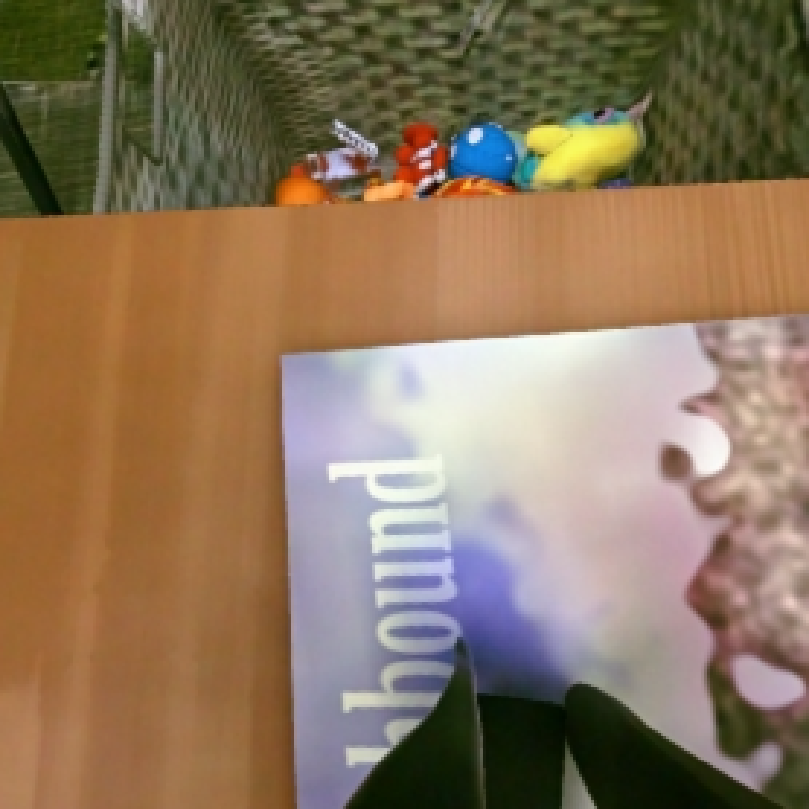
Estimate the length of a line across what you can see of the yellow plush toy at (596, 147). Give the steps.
Physical span: about 13.7 cm
Endpoints: (518, 160), (639, 141)
Span in the image = sqrt((639 - 518)^2 + (160 - 141)^2) = 122 px
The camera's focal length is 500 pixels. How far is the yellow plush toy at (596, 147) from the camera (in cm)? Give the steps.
Distance = focal length * physical span / span in the image = 500 * 13.7 / 122 = 56.1 cm
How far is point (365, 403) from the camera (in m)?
0.167
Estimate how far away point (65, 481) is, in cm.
18.1
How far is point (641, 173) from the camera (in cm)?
60.9
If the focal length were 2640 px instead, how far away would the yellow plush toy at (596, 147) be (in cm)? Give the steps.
Distance = focal length * physical span / span in the image = 2640 * 13.7 / 122 = 296.5 cm
